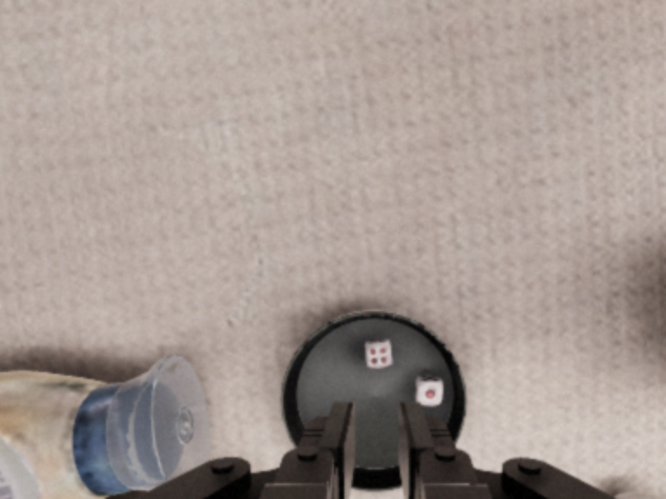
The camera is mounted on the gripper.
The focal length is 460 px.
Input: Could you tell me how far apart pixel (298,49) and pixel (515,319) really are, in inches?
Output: 6.1
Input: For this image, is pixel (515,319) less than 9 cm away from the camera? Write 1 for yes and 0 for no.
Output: 0
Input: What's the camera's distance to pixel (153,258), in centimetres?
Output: 22.5
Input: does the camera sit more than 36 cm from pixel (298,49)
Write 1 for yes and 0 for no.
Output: 0
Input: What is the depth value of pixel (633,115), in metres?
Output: 0.201
